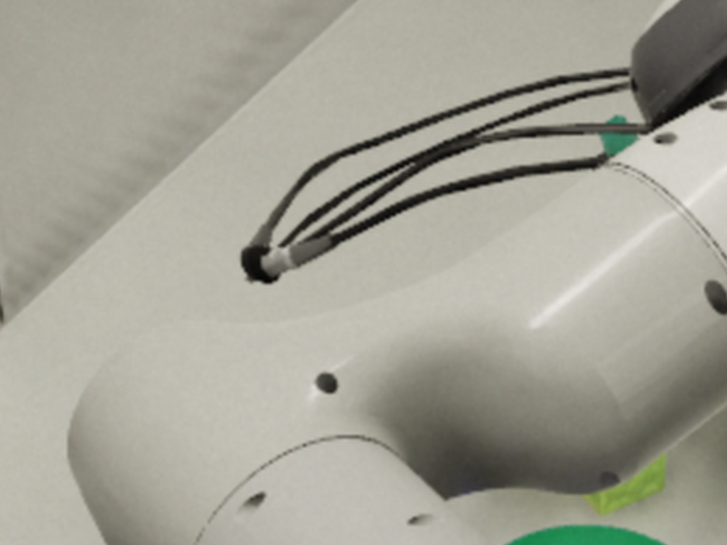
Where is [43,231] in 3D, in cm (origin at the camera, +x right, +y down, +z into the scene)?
(-25.0, -3.2, 189.9)

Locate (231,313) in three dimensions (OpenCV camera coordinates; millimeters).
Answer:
(-102, 32, 1882)

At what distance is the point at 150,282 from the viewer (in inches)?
75.55

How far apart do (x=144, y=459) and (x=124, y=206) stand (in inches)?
41.91

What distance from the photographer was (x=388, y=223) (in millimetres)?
1971

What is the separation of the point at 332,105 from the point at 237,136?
0.093 meters

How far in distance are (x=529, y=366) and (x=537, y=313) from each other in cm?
2.1

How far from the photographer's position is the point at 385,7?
2251 mm

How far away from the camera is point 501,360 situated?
939 mm

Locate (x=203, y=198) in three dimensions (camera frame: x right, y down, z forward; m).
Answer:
(-0.132, -0.061, 2.011)

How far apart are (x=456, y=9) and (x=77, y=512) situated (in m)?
0.736

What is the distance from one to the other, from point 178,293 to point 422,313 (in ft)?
3.182

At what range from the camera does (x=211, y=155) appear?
2061 mm

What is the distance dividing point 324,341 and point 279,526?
0.092m

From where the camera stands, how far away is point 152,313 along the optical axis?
1.886 metres

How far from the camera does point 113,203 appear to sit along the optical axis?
198.1 centimetres

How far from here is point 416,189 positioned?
200.8cm

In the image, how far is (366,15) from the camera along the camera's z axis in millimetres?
2240
